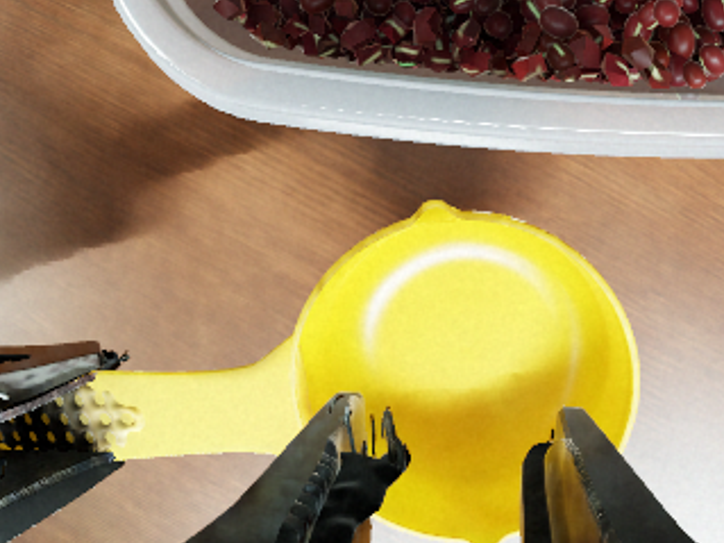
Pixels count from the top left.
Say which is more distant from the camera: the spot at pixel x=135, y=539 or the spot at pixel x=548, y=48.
spot at pixel x=135, y=539
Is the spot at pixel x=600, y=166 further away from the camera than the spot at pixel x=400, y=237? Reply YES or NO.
YES
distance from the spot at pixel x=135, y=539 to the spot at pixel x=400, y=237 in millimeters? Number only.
158
